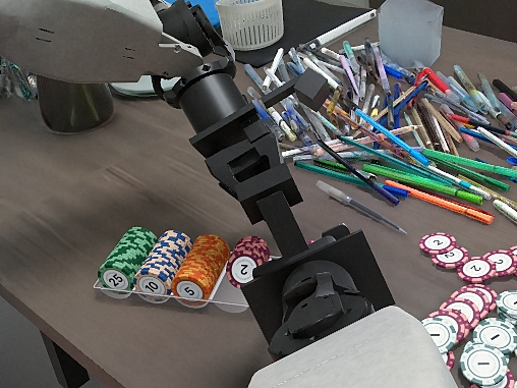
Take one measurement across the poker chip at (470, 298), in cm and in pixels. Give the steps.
Physical size: about 3.6 cm
Opposite edges: (458, 290), (488, 311)
Apparent size = sqrt((488 - 458)^2 + (311 - 290)^2) = 37 px
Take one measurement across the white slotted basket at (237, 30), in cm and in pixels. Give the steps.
Physical size: about 11.4 cm
Opposite edges: (217, 11), (281, 6)
Apparent size = sqrt((281 - 217)^2 + (11 - 6)^2) = 64 px
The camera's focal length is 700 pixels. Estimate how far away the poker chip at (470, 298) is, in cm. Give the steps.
Distance = focal length * physical size / apparent size = 700 * 3.6 / 37 = 68.1 cm
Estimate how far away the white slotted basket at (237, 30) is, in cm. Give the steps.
Distance = focal length * physical size / apparent size = 700 * 11.4 / 64 = 124.7 cm
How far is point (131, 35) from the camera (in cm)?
61.6
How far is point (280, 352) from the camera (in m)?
0.391
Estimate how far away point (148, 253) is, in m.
0.725
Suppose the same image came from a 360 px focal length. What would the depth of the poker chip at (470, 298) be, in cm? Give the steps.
Distance = focal length * physical size / apparent size = 360 * 3.6 / 37 = 35.0 cm
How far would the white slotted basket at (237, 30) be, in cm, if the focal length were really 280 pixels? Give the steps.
Distance = focal length * physical size / apparent size = 280 * 11.4 / 64 = 49.9 cm
